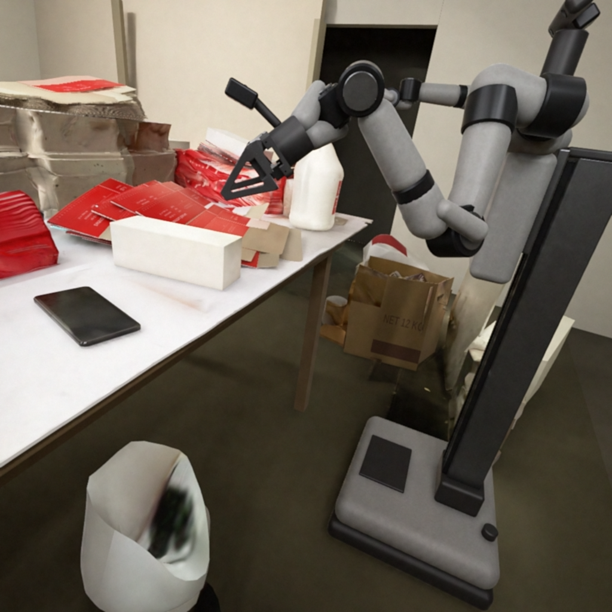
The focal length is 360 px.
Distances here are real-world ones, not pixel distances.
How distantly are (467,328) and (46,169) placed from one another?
2.01 m

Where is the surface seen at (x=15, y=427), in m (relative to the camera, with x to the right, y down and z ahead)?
(-0.266, 0.111, 0.333)

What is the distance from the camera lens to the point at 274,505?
1266 mm

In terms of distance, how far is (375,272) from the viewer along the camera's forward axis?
1.98 meters

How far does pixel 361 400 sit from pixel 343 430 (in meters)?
0.24

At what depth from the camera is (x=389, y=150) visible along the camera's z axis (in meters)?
0.52

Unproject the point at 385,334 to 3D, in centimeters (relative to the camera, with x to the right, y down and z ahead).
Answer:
(45.7, 16.7, 210.5)

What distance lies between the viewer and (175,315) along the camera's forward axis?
557mm

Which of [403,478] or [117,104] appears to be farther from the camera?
[403,478]

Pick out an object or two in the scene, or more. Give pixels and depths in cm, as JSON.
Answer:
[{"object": "black phone", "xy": [97, 319], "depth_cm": 50.0}, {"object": "cardboard waste box", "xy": [404, 333], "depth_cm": 206.7}, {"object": "white plastic jug", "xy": [324, 173], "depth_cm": 105.9}, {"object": "white block", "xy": [143, 248], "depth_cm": 66.6}]

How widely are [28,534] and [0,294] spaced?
0.95m

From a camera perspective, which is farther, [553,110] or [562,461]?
[562,461]

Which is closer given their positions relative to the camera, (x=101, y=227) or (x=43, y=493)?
(x=101, y=227)

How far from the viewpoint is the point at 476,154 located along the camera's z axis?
0.62 metres

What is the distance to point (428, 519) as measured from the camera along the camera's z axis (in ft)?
3.56

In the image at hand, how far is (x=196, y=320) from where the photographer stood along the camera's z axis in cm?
55.1

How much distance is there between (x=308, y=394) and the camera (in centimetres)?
170.9

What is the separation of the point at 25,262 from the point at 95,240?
166 mm
